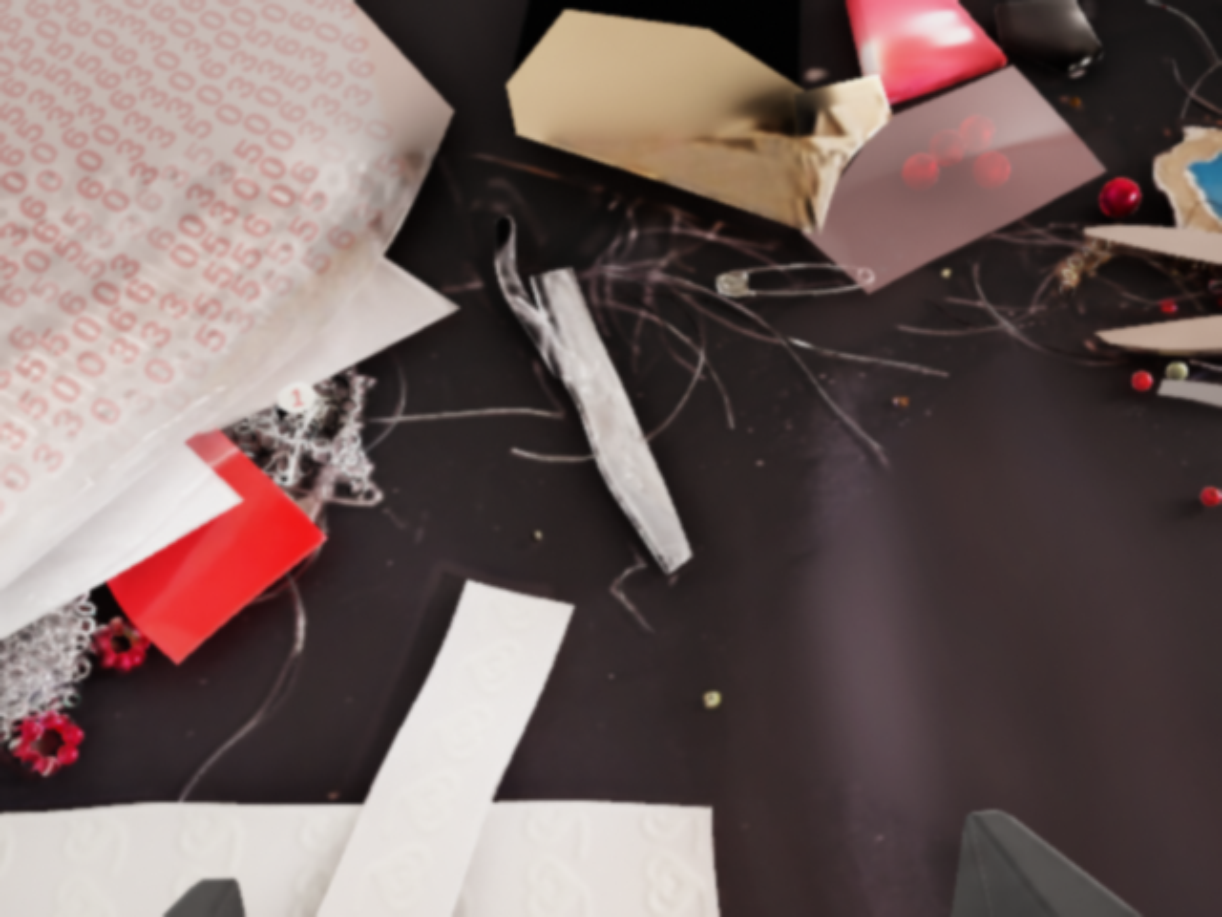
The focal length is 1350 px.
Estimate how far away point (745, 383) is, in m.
0.30
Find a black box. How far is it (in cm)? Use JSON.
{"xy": [737, 119], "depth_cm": 31.0}
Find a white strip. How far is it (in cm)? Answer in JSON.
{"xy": [384, 872], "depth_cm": 23.9}
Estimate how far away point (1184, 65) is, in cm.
35.0
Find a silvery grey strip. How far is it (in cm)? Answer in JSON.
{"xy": [648, 503], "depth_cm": 27.9}
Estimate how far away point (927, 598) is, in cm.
27.5
